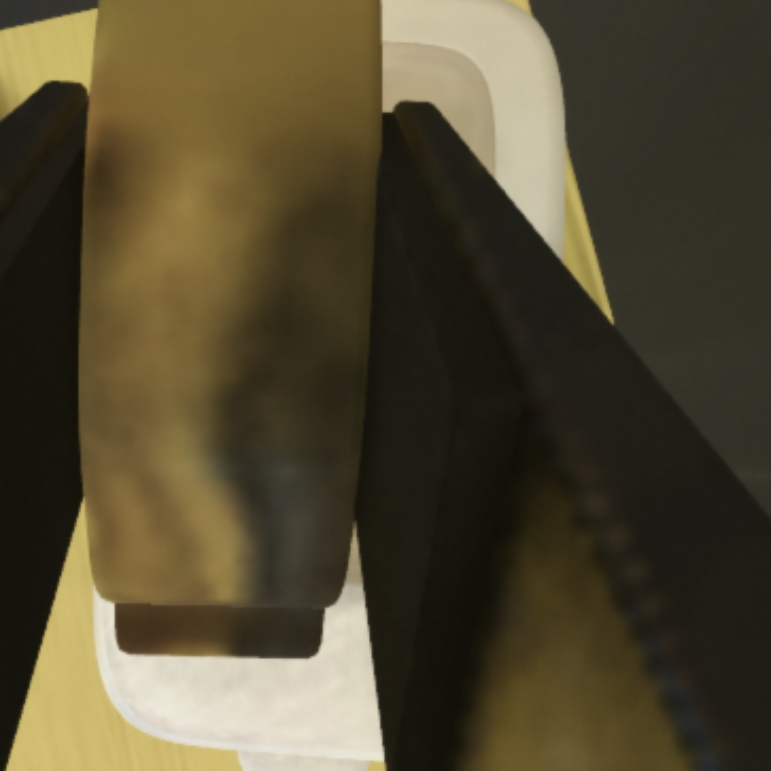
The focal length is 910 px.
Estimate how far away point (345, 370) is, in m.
0.072
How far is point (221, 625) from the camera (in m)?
0.101
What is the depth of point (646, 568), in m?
0.031
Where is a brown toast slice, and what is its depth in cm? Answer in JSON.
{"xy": [260, 396], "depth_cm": 7.2}
